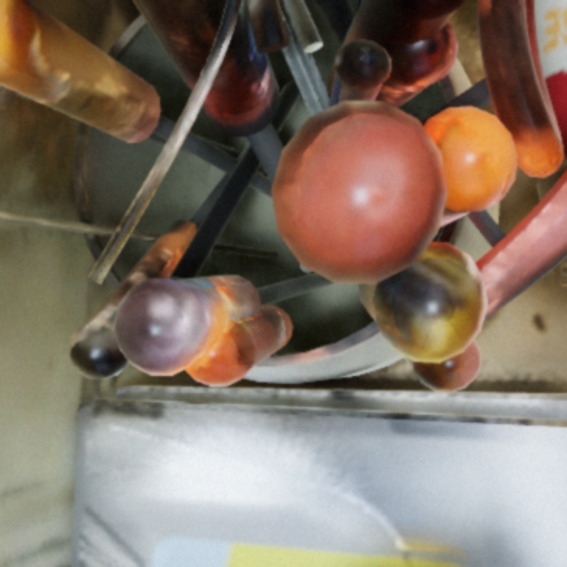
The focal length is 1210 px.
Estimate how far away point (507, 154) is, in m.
0.275
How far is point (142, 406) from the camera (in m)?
0.428
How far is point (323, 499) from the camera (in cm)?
41.7
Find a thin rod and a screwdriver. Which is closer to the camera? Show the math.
Thin rod: at (16, 218), depth ≈ 33.8 cm
Screwdriver: at (342, 170), depth ≈ 23.9 cm
Comparison: 23.9 < 33.8
Closer to the camera: screwdriver
